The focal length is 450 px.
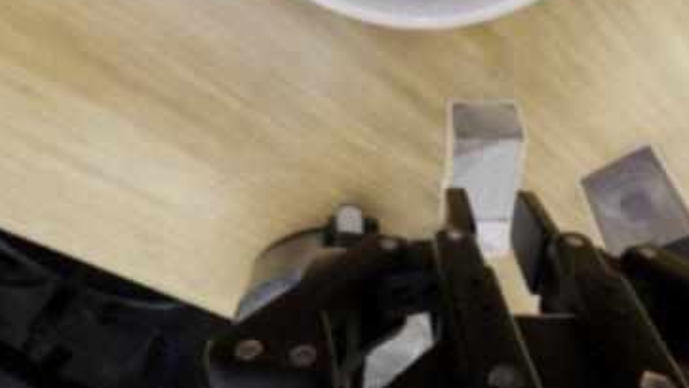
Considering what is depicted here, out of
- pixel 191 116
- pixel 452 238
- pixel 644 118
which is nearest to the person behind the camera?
pixel 452 238

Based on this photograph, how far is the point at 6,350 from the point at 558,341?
1.396 metres

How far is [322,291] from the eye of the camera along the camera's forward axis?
0.100 m

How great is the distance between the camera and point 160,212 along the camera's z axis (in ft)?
1.023

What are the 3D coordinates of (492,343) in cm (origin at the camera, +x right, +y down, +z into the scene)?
(2.7, 2.7, 7.5)

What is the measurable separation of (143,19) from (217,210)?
0.117 meters

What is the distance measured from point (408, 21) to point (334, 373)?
0.399ft

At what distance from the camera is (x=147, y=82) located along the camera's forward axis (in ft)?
0.821

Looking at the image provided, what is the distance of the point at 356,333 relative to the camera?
0.109 metres

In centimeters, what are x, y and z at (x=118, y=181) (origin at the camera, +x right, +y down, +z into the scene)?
(-13.0, -0.6, 29.9)

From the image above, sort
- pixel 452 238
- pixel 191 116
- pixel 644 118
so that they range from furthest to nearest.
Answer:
1. pixel 191 116
2. pixel 644 118
3. pixel 452 238

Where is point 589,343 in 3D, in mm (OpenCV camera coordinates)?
(51, 31, 84)

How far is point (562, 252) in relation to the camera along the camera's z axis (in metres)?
0.111

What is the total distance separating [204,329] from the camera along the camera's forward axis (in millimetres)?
1916

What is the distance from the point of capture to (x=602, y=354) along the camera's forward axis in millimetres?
75

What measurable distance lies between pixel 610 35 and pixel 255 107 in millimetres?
176

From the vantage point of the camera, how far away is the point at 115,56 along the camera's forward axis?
24.3 centimetres

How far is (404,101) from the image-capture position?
0.233 m

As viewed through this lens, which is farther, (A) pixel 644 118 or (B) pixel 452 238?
(A) pixel 644 118

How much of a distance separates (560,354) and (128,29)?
231 mm

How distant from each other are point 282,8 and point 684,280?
0.621 ft

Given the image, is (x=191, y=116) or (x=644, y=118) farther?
(x=191, y=116)
